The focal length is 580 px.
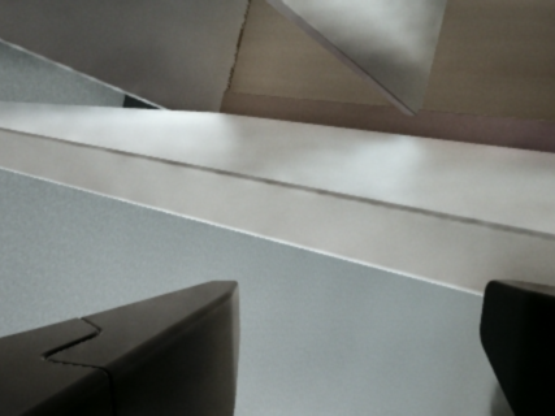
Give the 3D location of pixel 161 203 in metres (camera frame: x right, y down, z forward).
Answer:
(-0.030, -0.001, 0.152)

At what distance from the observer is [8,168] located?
193mm

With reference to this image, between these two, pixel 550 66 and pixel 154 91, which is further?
pixel 154 91

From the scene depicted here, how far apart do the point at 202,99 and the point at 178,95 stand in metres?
0.030

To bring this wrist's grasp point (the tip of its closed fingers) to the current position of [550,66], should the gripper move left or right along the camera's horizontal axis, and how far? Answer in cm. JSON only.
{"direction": "right", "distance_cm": 17.7}

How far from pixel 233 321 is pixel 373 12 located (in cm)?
32.1

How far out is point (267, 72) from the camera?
0.538 metres

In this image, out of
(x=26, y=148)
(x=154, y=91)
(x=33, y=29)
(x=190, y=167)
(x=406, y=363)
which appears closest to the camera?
(x=190, y=167)

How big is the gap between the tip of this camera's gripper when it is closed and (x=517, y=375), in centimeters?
2.4

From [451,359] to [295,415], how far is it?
1.016 meters

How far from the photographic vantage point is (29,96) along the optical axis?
0.536 meters

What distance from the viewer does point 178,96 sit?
50.6 centimetres

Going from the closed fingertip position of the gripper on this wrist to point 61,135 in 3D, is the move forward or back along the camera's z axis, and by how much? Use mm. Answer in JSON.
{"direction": "forward", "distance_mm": 95}

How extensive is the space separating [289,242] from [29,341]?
0.294 feet

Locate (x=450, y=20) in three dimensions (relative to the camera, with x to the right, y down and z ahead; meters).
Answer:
(0.134, -0.146, 0.450)

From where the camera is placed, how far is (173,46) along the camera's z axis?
0.491 meters

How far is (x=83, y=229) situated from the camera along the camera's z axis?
0.614 metres

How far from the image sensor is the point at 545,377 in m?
0.071

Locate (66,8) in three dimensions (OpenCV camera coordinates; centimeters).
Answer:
(-14.7, -13.9, 40.3)

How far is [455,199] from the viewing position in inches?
5.02

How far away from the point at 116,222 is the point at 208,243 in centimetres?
16.8

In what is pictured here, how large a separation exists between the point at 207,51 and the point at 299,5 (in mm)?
247

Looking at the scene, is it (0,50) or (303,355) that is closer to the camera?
(0,50)

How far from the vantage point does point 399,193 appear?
129 mm

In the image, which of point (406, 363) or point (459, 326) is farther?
point (459, 326)

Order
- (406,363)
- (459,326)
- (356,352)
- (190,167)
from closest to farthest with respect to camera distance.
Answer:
(190,167), (356,352), (406,363), (459,326)

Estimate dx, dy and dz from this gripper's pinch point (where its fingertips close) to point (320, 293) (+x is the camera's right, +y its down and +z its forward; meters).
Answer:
(0.067, 0.144, 0.992)
